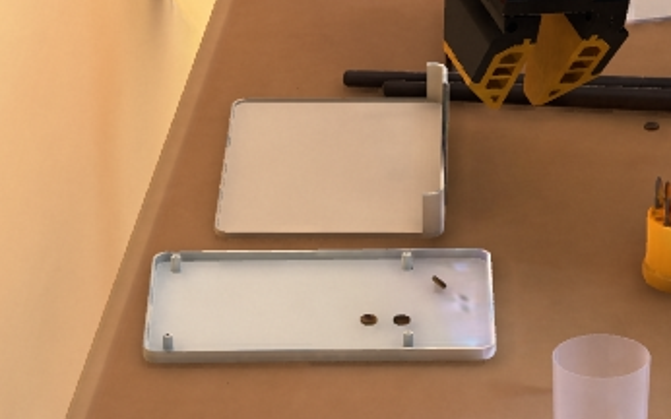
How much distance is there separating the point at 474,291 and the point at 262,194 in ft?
0.522

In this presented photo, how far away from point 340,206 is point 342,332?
0.145m

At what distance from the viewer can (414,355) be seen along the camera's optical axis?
6.231ft

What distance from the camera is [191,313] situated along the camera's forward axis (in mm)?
1947

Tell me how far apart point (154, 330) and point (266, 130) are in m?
0.243

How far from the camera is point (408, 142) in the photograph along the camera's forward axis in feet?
6.984

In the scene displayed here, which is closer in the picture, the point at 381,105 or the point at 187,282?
the point at 187,282

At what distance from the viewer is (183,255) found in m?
1.999

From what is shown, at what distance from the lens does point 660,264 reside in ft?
6.442

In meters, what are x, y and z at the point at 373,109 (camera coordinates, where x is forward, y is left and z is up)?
(2.170, -0.021, 0.055)

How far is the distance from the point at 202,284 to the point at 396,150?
0.187 metres

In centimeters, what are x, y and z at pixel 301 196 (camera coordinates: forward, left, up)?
(206.8, 1.8, 0.7)

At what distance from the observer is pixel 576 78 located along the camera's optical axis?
199.3 cm

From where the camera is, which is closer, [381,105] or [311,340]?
[311,340]

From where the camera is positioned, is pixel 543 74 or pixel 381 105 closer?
pixel 543 74

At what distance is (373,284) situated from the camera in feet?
6.474

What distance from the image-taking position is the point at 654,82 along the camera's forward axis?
7.132 feet
